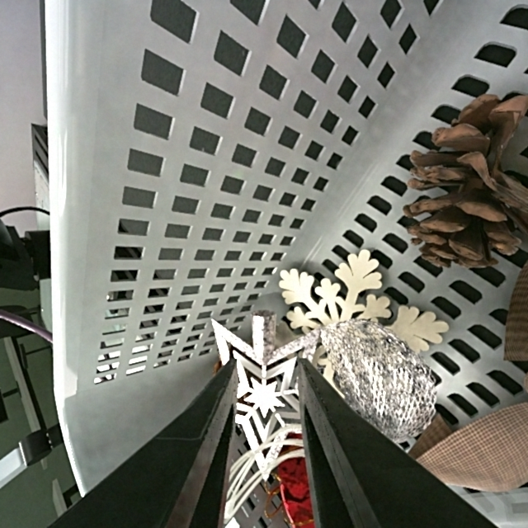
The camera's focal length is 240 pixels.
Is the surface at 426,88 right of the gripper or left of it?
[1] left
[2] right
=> [2]
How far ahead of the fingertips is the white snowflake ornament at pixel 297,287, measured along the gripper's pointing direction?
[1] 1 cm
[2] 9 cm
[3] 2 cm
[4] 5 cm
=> [4]
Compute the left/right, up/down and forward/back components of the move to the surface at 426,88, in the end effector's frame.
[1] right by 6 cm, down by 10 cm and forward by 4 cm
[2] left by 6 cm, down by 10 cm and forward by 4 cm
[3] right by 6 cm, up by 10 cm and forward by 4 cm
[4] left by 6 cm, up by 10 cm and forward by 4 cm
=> [3]
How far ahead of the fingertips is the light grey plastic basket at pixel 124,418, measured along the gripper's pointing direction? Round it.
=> 3 cm
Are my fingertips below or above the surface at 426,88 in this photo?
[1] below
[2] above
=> [1]
